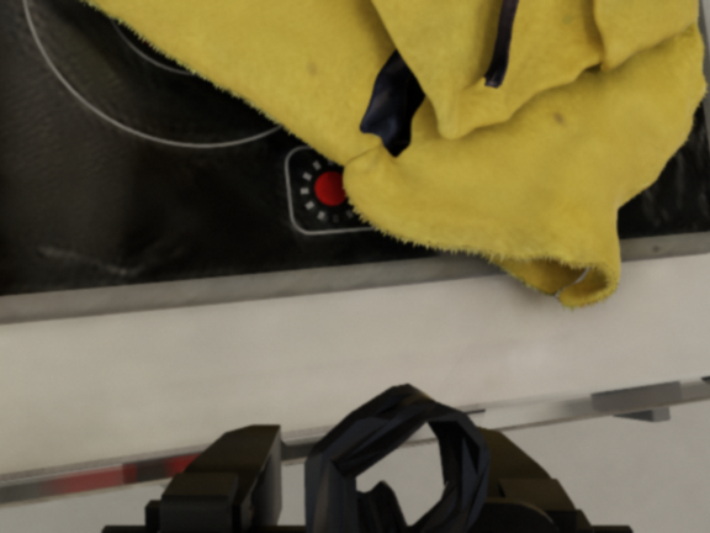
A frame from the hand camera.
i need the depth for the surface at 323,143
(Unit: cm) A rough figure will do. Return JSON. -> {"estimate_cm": 28}
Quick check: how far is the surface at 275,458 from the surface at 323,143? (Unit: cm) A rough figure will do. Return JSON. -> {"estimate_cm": 12}
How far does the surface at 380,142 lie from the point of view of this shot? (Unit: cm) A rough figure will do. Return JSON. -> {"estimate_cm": 29}
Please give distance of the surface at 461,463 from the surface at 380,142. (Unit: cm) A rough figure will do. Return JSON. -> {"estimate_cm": 19}
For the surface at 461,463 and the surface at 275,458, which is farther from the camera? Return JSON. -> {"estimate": "surface at 275,458"}
